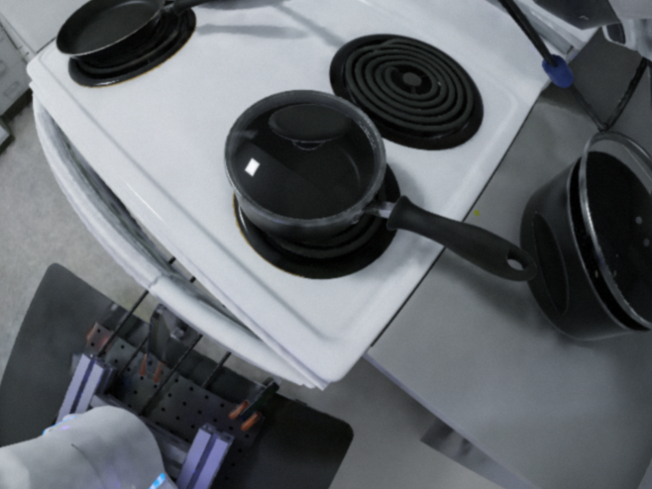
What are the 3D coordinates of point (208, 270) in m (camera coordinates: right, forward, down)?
(-0.120, 0.337, 0.027)

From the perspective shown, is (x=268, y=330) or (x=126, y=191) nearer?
(x=268, y=330)

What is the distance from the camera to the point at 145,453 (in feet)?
1.05

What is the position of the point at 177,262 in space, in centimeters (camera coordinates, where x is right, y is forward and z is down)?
(-57.1, 124.1, 6.9)

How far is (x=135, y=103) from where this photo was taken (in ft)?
1.31

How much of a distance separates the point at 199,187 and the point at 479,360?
1.207 feet

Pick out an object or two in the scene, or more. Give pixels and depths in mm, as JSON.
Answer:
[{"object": "small black frying pan", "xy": [99, 18], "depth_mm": 436}, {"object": "saucepan", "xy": [426, 225], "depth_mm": 284}, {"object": "glass lid", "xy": [616, 236], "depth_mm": 240}]

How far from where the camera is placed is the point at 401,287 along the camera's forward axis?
35.3 centimetres

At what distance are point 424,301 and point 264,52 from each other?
0.41 meters

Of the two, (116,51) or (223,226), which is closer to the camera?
(223,226)

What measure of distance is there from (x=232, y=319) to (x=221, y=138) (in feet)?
0.74

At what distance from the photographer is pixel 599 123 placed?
225mm

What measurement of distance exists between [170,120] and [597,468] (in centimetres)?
76.1

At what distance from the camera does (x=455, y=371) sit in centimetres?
33.2

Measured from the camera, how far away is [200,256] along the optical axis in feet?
1.11

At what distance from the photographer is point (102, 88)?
0.40 metres

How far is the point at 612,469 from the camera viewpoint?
0.30 meters

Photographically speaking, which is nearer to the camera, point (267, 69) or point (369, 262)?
point (369, 262)
